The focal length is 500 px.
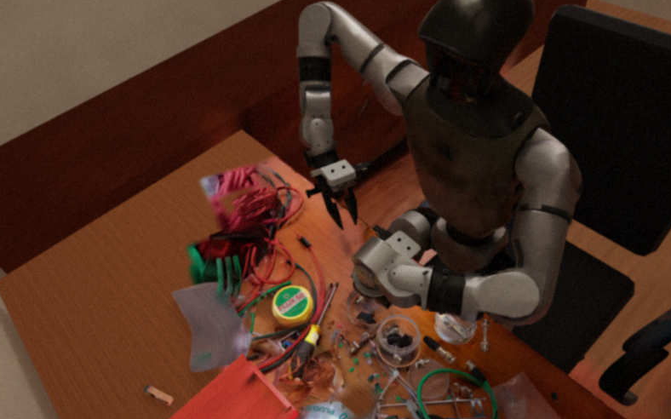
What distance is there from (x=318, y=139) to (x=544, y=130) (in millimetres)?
359

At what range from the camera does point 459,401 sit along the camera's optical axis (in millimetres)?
808

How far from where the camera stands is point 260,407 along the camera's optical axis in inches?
32.25

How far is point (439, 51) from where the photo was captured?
2.108ft

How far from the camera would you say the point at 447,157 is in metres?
0.773

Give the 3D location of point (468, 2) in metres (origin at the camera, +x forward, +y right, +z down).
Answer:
(0.582, 0.154, -0.239)

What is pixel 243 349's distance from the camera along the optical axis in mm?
859

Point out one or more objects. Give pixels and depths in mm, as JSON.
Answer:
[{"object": "translucent grey bag", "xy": [203, 317], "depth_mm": 874}, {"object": "red bin", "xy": [227, 407], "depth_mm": 823}, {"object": "screwdriver", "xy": [308, 346], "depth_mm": 860}]

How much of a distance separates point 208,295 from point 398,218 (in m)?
0.456

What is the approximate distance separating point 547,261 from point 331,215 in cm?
37.8

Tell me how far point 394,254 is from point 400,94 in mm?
275

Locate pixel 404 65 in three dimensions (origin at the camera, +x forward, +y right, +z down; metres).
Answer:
(0.833, 0.115, -0.240)

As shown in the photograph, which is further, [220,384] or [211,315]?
[211,315]

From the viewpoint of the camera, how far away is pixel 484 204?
805 millimetres

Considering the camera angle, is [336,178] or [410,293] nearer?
[410,293]

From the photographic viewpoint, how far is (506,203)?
0.811m

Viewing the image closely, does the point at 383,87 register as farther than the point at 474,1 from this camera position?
Yes

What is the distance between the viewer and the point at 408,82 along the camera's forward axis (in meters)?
0.808
